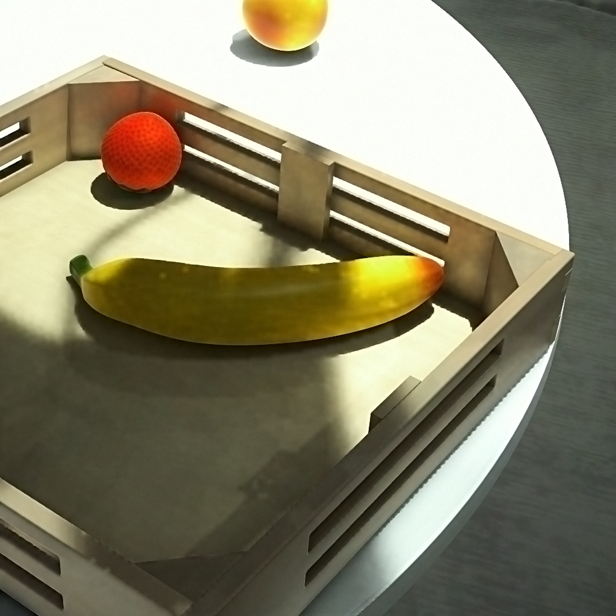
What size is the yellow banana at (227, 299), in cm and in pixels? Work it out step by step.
Physical size ≈ 16.2 cm
Edges: (84, 299), (424, 300)
Size in pixels = √((424 − 84)² + (300 − 299)²) = 340 px
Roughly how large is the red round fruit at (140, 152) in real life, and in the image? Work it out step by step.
Physical size ≈ 4.3 cm
Edges: (102, 161), (180, 143)
Size in pixels = √((180 − 102)² + (161 − 143)²) = 80 px
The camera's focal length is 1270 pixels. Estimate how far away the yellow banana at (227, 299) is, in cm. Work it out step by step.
Distance = focal length × physical size / size in pixels = 1270 × 16.2 / 340 = 60.5 cm
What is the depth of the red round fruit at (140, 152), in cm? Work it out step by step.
Distance = focal length × physical size / size in pixels = 1270 × 4.3 / 80 = 68.3 cm
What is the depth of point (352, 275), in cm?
60.1
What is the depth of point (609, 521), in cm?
156.0
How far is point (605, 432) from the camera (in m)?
1.69
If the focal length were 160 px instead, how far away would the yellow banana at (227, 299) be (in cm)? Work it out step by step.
Distance = focal length × physical size / size in pixels = 160 × 16.2 / 340 = 7.6 cm
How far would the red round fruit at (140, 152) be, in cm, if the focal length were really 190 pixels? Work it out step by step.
Distance = focal length × physical size / size in pixels = 190 × 4.3 / 80 = 10.2 cm
